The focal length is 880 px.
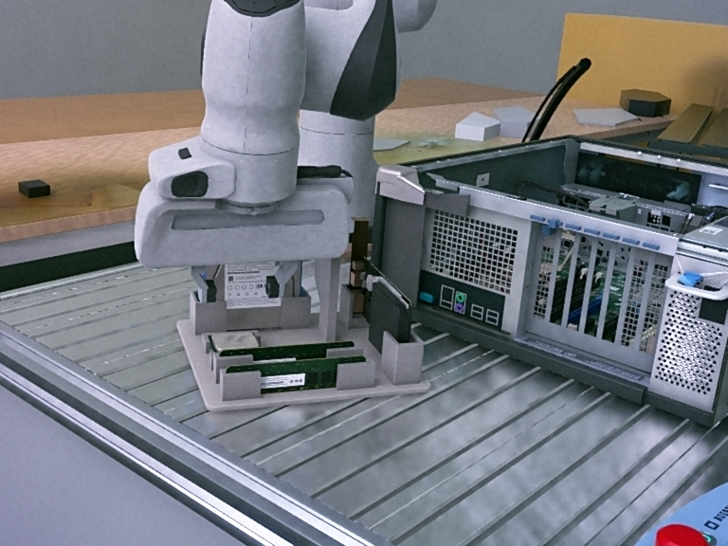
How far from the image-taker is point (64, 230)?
1.480m

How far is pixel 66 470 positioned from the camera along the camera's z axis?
860mm

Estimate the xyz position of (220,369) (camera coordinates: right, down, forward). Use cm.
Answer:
(-13.0, 8.7, 79.2)

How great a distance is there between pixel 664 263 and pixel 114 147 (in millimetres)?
1524

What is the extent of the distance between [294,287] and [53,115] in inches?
67.70

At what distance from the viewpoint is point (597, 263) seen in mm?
1187

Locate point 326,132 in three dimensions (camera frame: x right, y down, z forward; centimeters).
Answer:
(-5.3, -19.7, 122.8)

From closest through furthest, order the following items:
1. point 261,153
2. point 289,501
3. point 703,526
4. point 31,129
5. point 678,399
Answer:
point 703,526 → point 289,501 → point 261,153 → point 678,399 → point 31,129

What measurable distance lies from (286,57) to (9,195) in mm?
1038

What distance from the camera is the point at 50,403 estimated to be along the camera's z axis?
0.826 m

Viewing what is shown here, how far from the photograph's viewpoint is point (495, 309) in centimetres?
95.5

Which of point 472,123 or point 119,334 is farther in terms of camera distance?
point 472,123

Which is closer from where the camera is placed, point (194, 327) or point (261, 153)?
point (261, 153)

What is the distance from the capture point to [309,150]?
1.248m

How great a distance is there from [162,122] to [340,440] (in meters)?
1.842

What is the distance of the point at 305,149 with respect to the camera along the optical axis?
1253 mm

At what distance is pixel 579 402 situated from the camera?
0.851 metres

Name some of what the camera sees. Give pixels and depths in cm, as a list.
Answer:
- ram stick [275,380]: 80.5 cm
